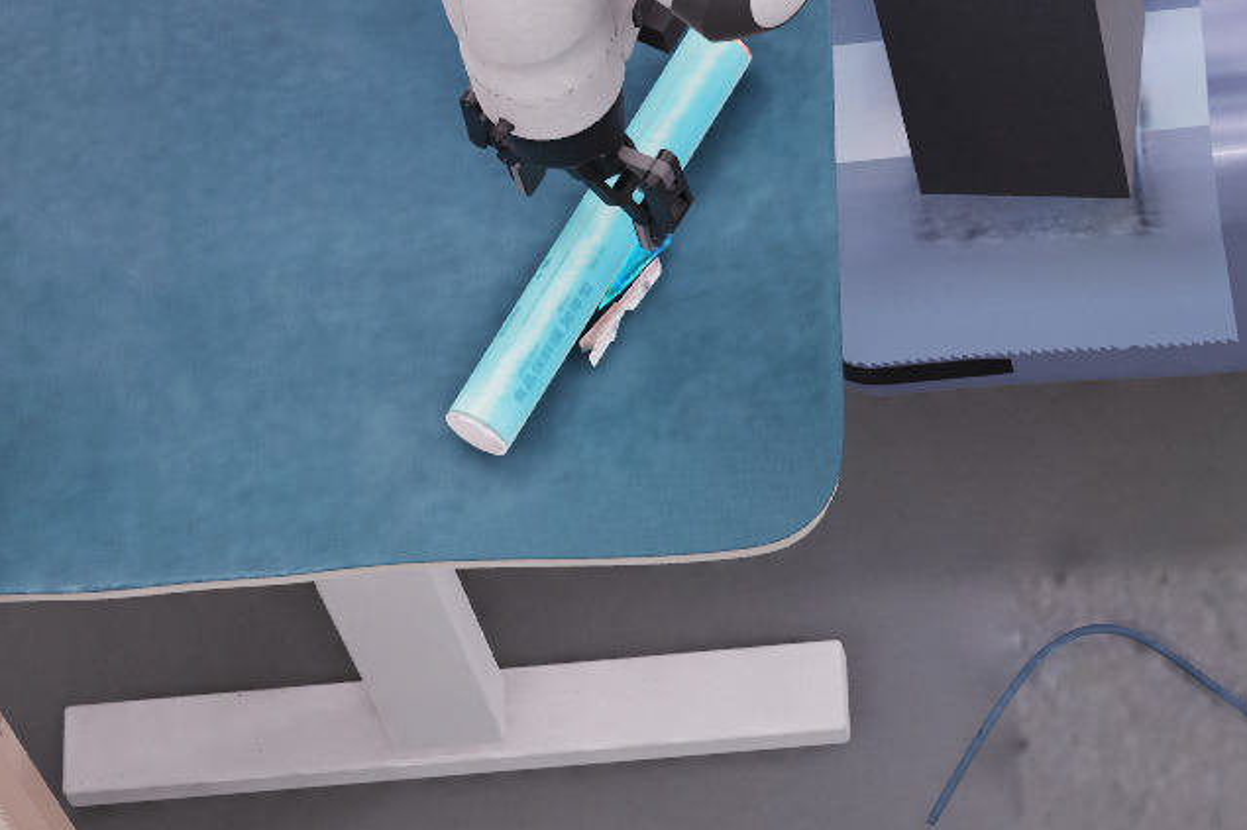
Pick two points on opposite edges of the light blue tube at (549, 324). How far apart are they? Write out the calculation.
True size ~ 5.9 cm
Opposite edges: (516, 304), (599, 356)
Size in pixels = sqrt((599 - 516)**2 + (356 - 304)**2) = 98 px
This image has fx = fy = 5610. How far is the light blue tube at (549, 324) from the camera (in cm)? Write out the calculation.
Distance = focal length * true size / size in pixels = 5610 * 5.9 / 98 = 337.7 cm
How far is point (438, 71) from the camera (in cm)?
348.6
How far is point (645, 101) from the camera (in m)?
3.406
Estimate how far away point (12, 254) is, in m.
3.487
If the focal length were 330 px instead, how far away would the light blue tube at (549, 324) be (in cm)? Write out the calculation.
Distance = focal length * true size / size in pixels = 330 * 5.9 / 98 = 19.9 cm
